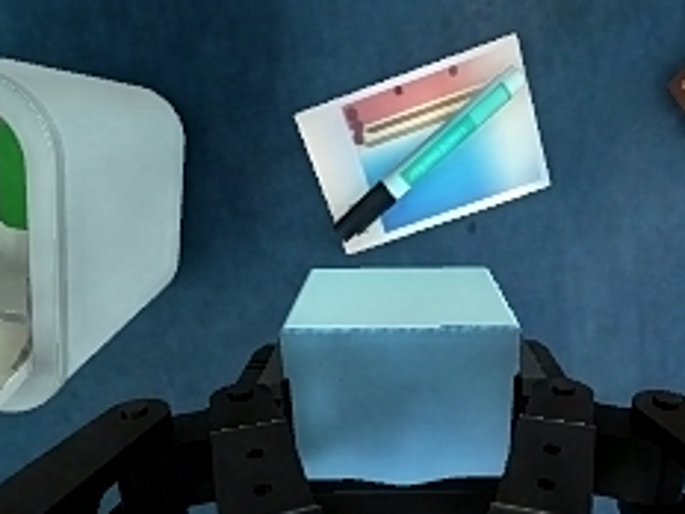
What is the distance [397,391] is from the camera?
12.1cm

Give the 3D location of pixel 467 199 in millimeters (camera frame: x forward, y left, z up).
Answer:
(386, -86, 37)

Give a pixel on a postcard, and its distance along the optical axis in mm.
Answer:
[352,143], 386 mm

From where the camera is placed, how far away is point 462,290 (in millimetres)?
139

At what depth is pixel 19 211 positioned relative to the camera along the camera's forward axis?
358 mm

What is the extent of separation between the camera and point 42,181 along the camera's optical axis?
0.781 ft

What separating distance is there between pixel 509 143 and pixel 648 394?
293 mm

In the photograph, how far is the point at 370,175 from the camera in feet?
1.277

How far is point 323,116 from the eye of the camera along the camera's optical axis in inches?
15.12

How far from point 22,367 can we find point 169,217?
145mm

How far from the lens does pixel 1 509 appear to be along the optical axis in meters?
0.084

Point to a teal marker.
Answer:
(403,178)

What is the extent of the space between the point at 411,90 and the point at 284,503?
0.334m

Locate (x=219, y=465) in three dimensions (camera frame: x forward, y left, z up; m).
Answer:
(0.082, 0.017, -0.030)

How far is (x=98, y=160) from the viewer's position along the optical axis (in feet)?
0.899
